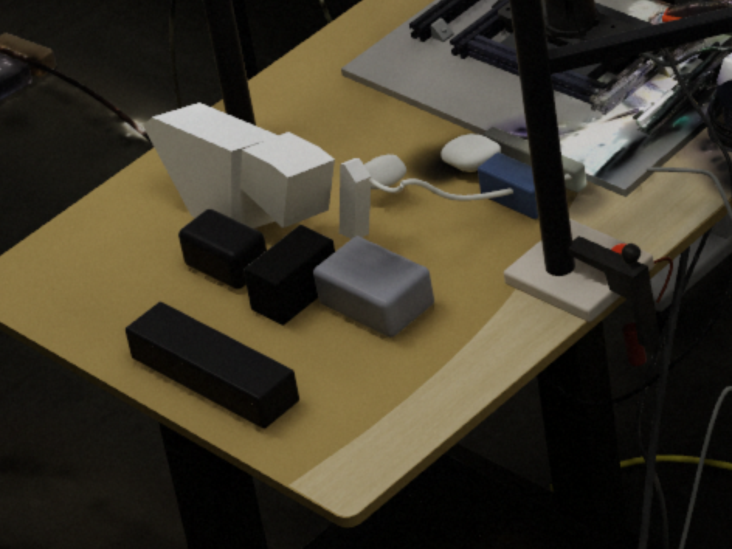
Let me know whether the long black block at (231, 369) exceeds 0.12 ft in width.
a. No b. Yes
b. Yes
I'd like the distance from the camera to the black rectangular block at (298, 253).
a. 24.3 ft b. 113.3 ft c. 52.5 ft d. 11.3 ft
d. 11.3 ft
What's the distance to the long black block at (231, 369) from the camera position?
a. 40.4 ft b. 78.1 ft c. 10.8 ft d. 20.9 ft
c. 10.8 ft
